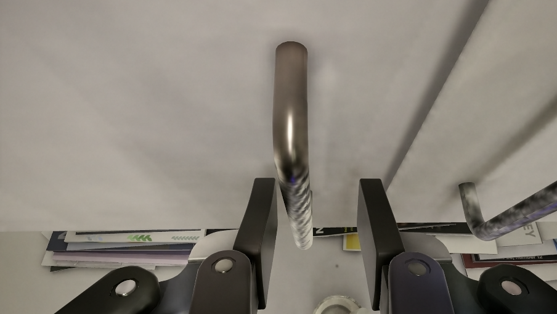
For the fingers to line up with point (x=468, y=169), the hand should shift 6.9 cm to the right.
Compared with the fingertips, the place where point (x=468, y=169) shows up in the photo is higher.
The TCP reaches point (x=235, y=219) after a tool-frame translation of 5.1 cm to the left, 6.4 cm down and 7.4 cm forward.
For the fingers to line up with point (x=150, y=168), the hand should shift 7.0 cm to the left.
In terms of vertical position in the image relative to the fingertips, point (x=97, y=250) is further down.
